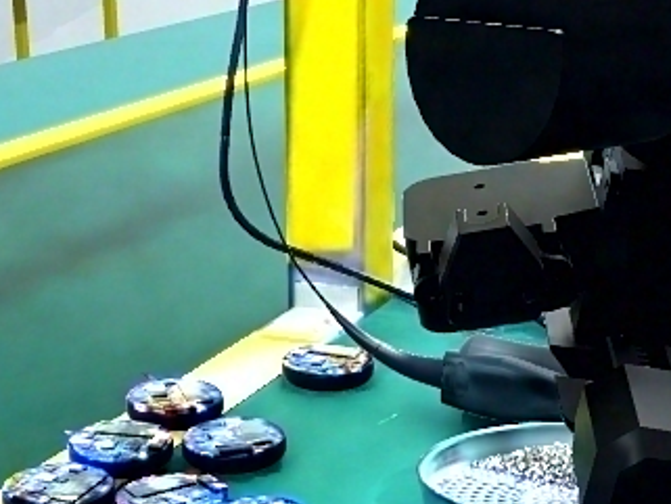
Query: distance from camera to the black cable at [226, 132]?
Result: 33.6 inches
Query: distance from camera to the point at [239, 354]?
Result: 32.6 inches
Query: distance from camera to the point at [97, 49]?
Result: 83.3 inches
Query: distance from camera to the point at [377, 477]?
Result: 26.2 inches
